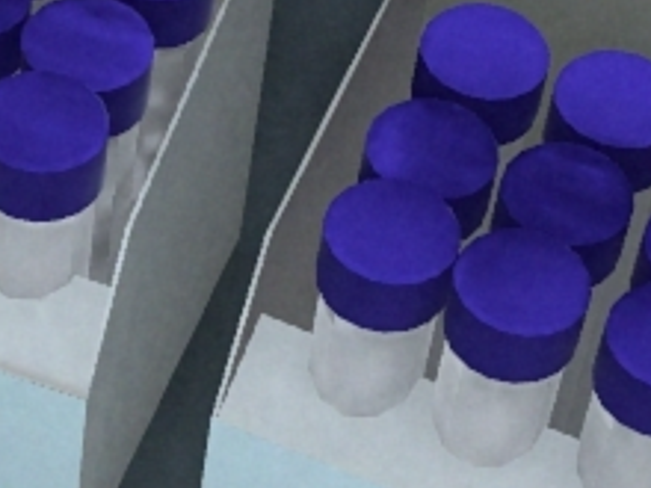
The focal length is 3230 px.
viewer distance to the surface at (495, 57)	77.7 cm
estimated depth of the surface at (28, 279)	77.2 cm
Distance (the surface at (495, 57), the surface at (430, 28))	1.8 cm
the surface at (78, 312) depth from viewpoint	77.6 cm
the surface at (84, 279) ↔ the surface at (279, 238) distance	5.0 cm
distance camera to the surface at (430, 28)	78.1 cm
